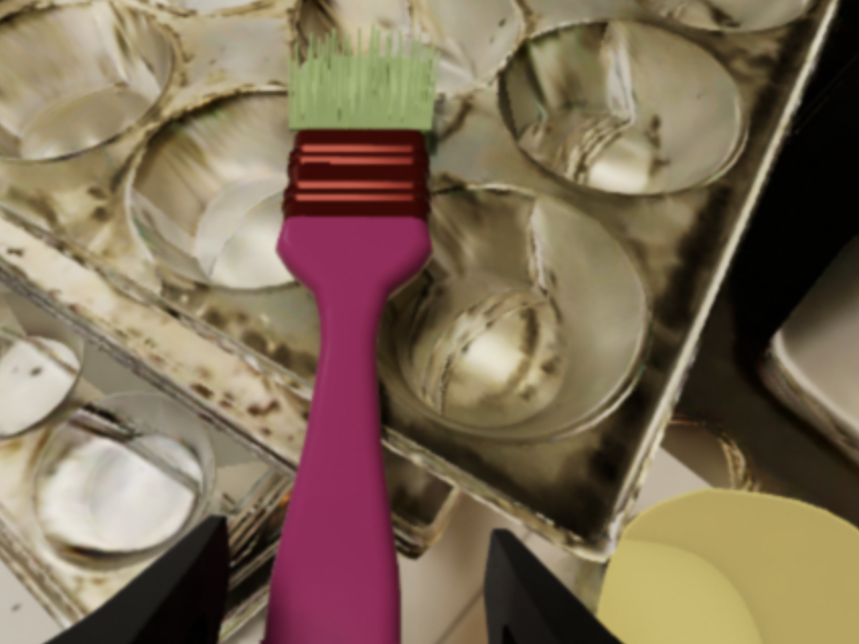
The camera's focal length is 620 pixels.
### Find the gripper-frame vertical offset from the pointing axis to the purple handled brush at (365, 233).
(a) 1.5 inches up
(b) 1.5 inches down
a

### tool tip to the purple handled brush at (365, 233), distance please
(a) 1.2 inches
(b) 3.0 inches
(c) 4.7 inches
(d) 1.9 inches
b

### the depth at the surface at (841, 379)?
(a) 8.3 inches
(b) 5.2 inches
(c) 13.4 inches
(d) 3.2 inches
c

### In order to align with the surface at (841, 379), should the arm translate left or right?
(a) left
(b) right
b

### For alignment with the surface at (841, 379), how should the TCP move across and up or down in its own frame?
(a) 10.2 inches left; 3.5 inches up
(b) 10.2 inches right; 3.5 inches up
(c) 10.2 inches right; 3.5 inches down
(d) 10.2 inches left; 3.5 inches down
c

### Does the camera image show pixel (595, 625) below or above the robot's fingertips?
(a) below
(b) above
a

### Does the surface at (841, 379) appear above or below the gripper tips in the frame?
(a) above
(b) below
a

